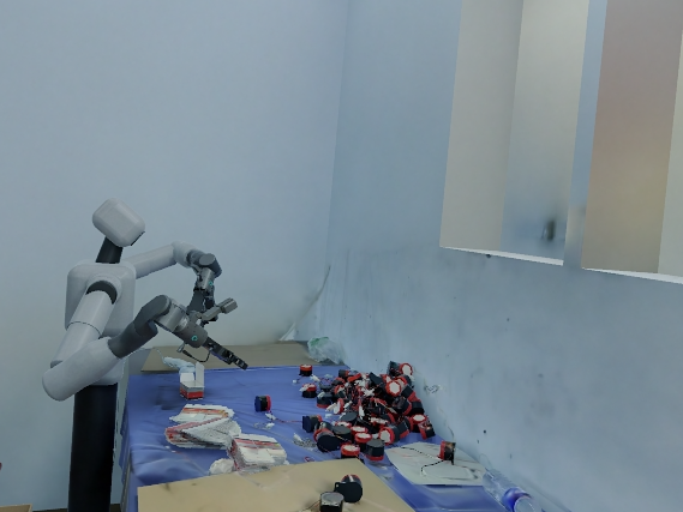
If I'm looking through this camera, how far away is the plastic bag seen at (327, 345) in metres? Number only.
2.92
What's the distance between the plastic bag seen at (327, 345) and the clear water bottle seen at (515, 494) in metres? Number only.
1.50
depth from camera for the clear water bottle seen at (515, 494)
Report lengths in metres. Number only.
1.50
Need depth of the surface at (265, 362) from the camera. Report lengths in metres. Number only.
2.81
